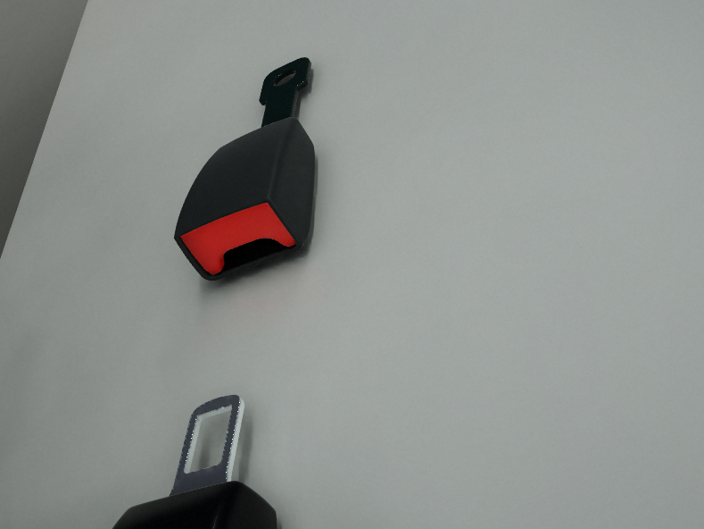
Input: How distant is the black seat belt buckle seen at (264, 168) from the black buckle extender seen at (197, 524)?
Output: 6.2 in
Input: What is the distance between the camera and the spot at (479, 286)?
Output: 11.7 in
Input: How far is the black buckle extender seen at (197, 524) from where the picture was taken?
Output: 9.6 in
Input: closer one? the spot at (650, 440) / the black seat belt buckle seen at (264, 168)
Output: the spot at (650, 440)
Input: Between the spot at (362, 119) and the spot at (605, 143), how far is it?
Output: 5.1 in
